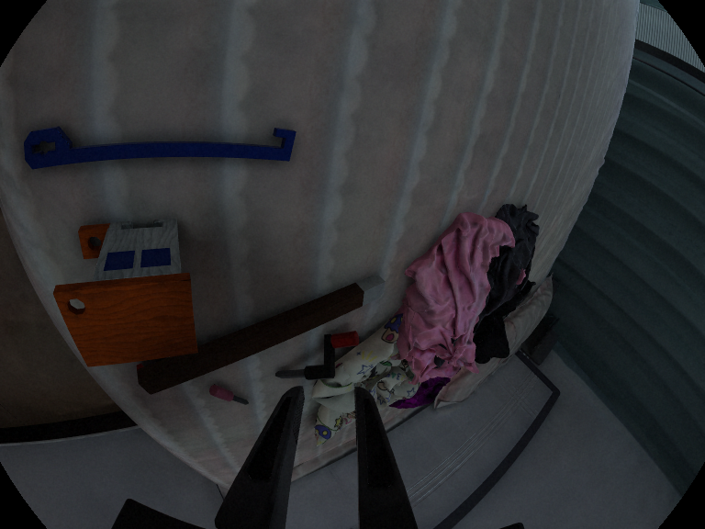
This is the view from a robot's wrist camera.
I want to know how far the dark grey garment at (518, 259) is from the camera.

40.2 centimetres

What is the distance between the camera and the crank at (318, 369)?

29.1 centimetres

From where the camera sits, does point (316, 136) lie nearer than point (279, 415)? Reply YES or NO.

NO

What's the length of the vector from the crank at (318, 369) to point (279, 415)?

19.6 centimetres

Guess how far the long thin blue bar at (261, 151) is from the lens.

15.2 centimetres

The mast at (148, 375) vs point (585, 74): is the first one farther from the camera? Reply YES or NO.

NO

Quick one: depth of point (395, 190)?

24.2 centimetres

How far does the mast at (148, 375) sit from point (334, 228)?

21.0 centimetres

